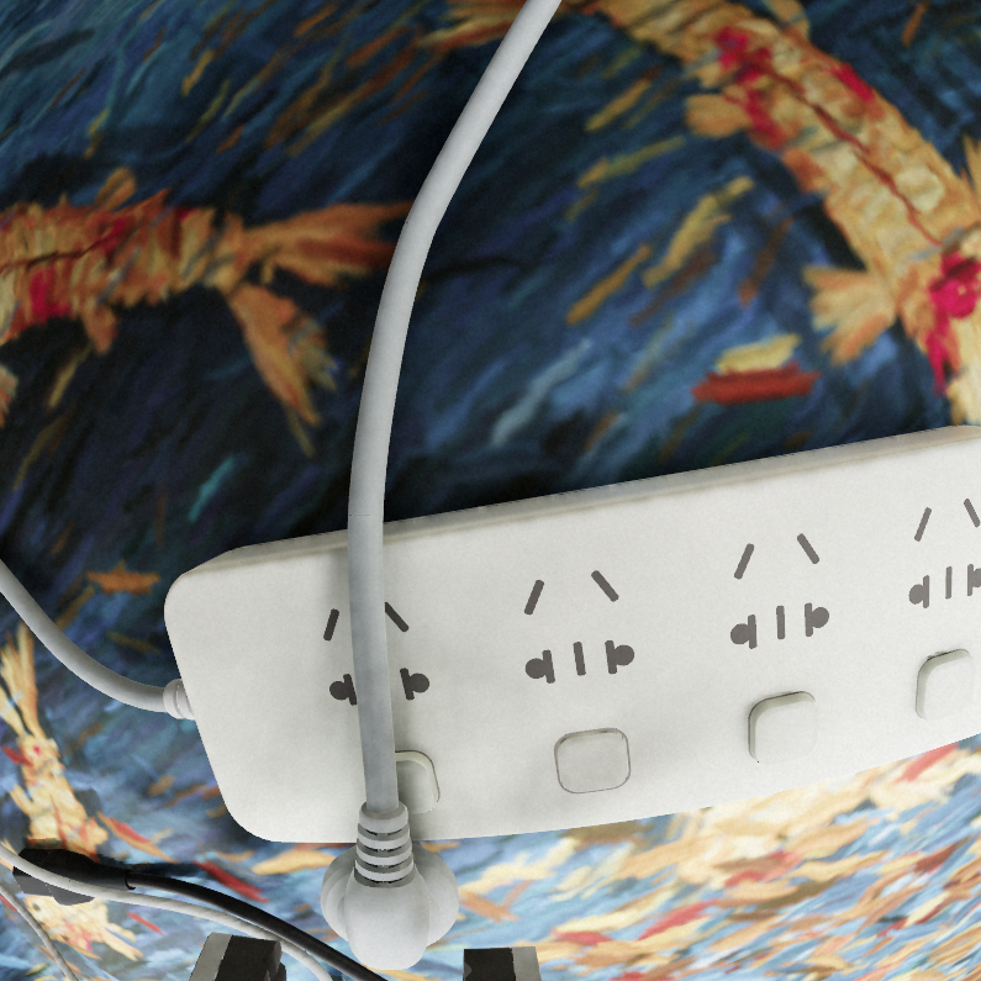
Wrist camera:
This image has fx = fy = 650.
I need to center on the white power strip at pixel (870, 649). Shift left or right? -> Right.
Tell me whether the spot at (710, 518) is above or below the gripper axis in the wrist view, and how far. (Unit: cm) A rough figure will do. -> Up by 9 cm.
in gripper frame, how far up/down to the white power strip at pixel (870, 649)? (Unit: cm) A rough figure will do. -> Up by 7 cm.
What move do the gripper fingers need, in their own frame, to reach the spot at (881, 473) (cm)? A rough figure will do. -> Right by 10 cm, up by 10 cm, forward by 1 cm.
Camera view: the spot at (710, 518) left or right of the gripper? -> Right.
